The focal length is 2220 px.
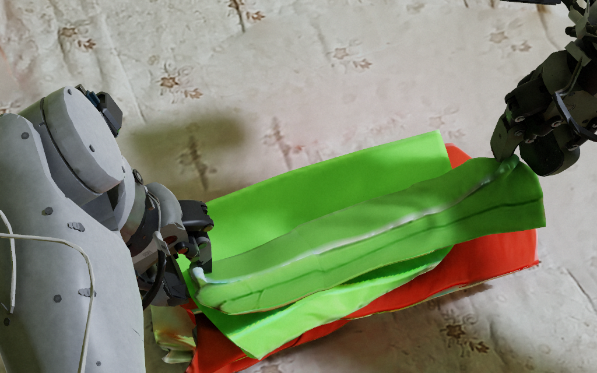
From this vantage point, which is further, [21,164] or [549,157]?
[549,157]

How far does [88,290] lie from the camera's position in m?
1.41

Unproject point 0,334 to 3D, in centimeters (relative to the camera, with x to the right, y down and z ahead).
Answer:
(-19.0, 9.5, 141.7)

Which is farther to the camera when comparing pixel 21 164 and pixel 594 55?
pixel 594 55

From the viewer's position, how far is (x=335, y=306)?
1765 millimetres

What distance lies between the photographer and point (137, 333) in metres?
1.44

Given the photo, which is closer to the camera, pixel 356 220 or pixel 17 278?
pixel 17 278

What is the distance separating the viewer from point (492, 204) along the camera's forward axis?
5.812ft

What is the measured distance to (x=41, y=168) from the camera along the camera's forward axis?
1.45 meters

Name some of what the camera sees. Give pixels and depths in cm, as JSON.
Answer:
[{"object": "folded green fabric", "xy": [380, 222], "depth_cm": 173.8}]

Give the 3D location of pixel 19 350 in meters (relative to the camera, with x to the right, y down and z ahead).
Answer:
(-0.176, 0.104, 1.404)

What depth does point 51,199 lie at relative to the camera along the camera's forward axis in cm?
143.5

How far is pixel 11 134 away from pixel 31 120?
0.02m

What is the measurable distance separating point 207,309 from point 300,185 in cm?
15.4

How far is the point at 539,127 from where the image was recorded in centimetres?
172.5

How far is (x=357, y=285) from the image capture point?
1782 millimetres

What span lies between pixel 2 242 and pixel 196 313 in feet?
1.19

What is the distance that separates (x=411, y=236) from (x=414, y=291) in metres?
0.10
